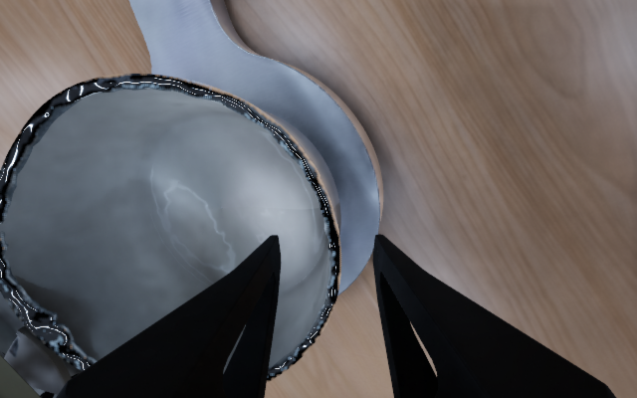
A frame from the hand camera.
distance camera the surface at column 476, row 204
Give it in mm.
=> about 160 millimeters
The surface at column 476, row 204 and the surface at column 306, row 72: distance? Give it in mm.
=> about 121 millimeters
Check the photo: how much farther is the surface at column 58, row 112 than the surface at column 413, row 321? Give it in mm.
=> about 21 millimeters
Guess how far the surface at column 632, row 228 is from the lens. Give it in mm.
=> about 144 millimeters
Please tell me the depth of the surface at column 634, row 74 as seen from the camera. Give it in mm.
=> about 125 millimeters
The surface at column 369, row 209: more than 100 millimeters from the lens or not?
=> yes
